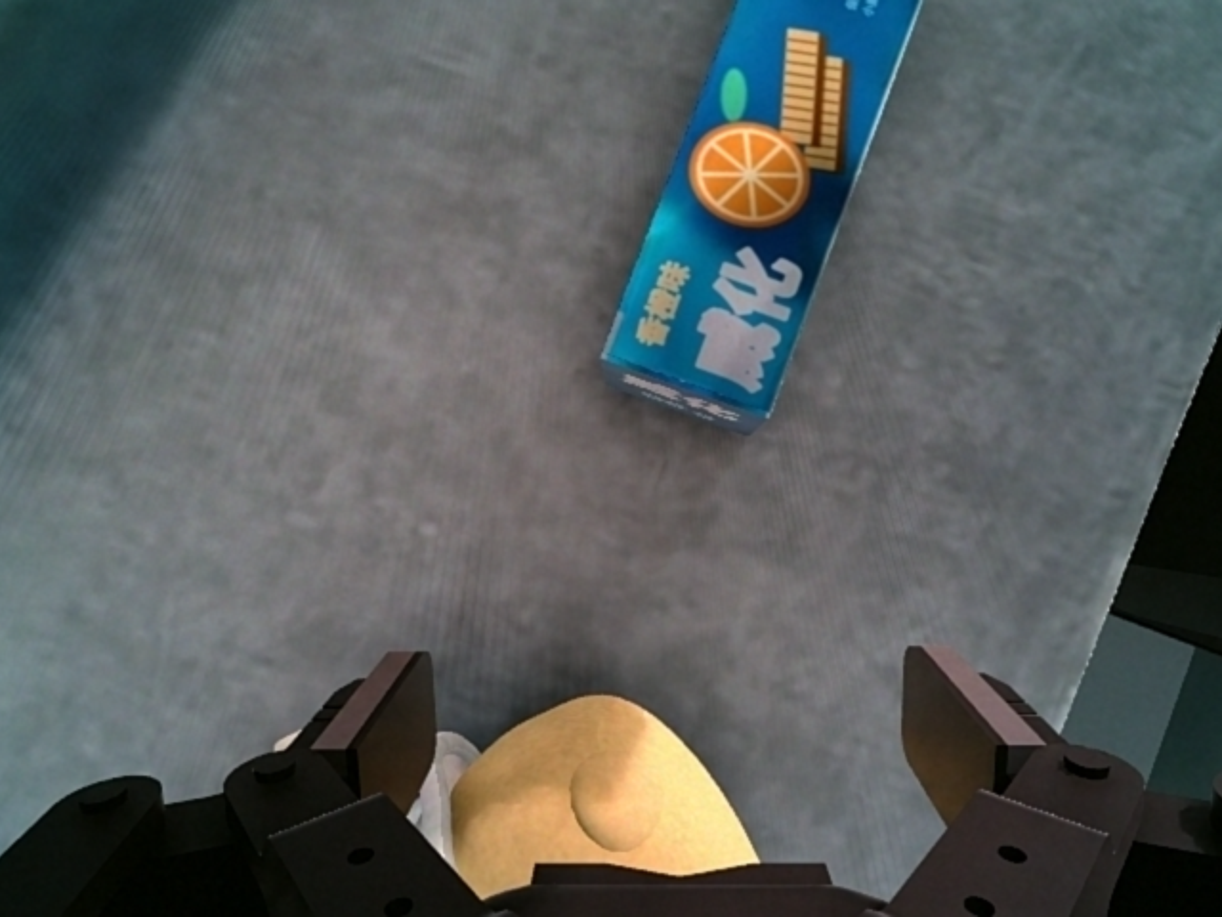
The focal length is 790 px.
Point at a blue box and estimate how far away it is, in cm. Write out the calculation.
Position in the image: (781, 176)
Opposite edges: (676, 160), (841, 221)
Size in pixels = sqrt((841 - 676)^2 + (221 - 160)^2) = 176 px
True size: about 5.4 cm
Distance = focal length * true size / size in pixels = 790 * 5.4 / 176 = 24.2 cm
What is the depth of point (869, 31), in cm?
24.3
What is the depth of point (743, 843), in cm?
22.1
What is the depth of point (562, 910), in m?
0.08
